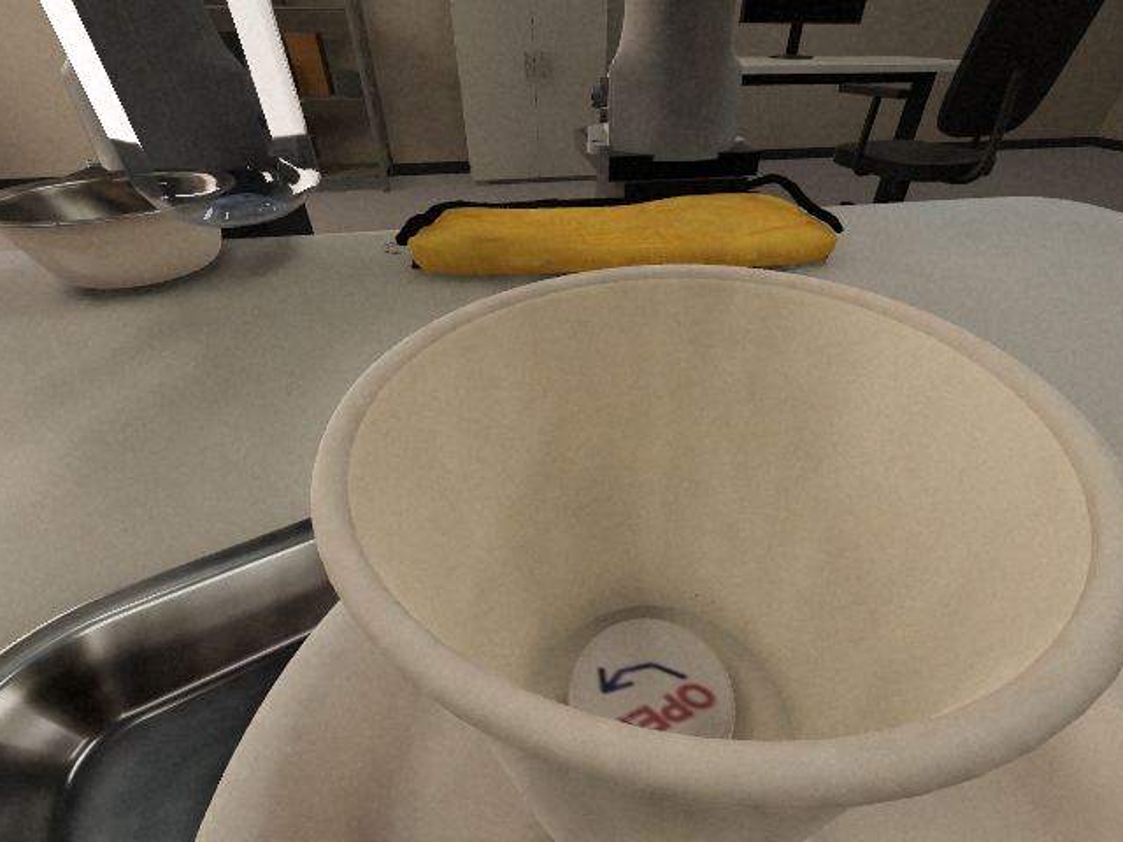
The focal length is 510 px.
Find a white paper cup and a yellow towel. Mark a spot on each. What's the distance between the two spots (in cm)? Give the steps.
White paper cup: at (578, 432), depth ≈ 9.5 cm
Yellow towel: at (578, 242), depth ≈ 33.5 cm
Gap across the image ≈ 11.8 cm
Depth gap = 33.5 - 9.5 = 24.0 cm
Total distance = √(gap across the image² + depth gap²) = √(11.8² + 24.0²) = 26.7 cm
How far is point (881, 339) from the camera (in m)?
0.069
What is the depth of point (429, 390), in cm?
6.9
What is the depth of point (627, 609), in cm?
12.4
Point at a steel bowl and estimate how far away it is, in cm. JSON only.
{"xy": [109, 213], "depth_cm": 35.6}
